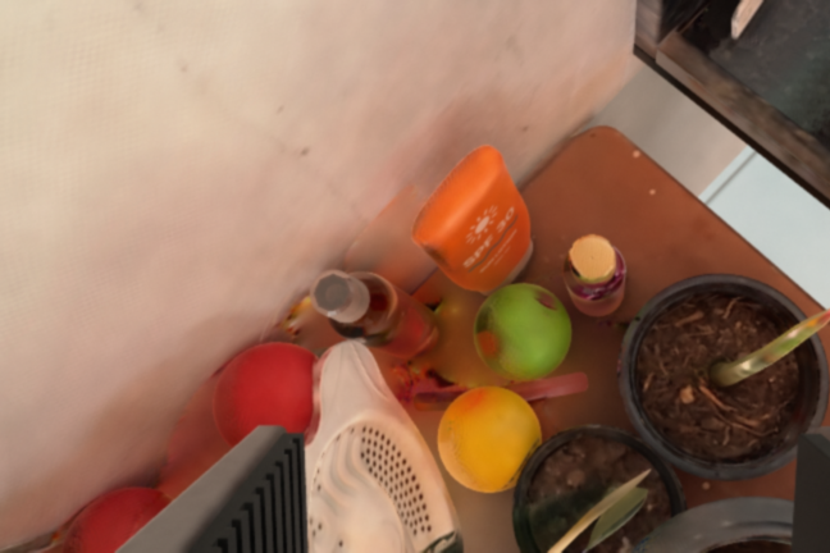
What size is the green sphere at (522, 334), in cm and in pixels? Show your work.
Actual span ≈ 6.8 cm
Opposite edges: (522, 283), (522, 381)
Span in pixels = 381 - 283 = 98 px
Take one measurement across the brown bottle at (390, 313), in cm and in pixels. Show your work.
Actual span ≈ 4.1 cm
Opposite edges: (372, 348), (402, 290)
Span in pixels = √((402 - 372)² + (348 - 290)²) = 65 px
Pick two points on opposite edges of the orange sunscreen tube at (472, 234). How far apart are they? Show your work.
Actual span ≈ 6.8 cm
Opposite edges: (440, 267), (517, 190)
Span in pixels = √((517 - 440)² + (267 - 190)²) = 109 px
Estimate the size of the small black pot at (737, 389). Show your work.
Actual span ≈ 12.9 cm
Opposite edges: (618, 362), (829, 392)
Span in pixels = √((829 - 618)² + (392 - 362)²) = 213 px
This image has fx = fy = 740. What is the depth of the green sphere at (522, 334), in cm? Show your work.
Distance from the camera = focal length · actual span / span in pixels = 740 · 6.8 / 98 = 51.3 cm
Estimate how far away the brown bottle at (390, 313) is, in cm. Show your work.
Distance from the camera = focal length · actual span / span in pixels = 740 · 4.1 / 65 = 46.7 cm
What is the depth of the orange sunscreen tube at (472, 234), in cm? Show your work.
Distance from the camera = focal length · actual span / span in pixels = 740 · 6.8 / 109 = 46.2 cm
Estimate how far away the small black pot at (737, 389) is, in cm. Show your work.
Distance from the camera = focal length · actual span / span in pixels = 740 · 12.9 / 213 = 44.8 cm
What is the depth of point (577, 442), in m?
0.48
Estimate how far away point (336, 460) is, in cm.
43.5
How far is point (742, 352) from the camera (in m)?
0.48
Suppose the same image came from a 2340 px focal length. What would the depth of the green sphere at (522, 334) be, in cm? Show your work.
Distance from the camera = focal length · actual span / span in pixels = 2340 · 6.8 / 98 = 162.4 cm
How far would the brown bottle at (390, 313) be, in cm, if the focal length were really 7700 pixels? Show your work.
Distance from the camera = focal length · actual span / span in pixels = 7700 · 4.1 / 65 = 485.7 cm
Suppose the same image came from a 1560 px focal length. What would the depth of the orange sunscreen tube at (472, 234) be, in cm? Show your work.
Distance from the camera = focal length · actual span / span in pixels = 1560 · 6.8 / 109 = 97.3 cm
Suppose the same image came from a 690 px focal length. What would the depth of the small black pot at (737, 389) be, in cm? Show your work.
Distance from the camera = focal length · actual span / span in pixels = 690 · 12.9 / 213 = 41.8 cm
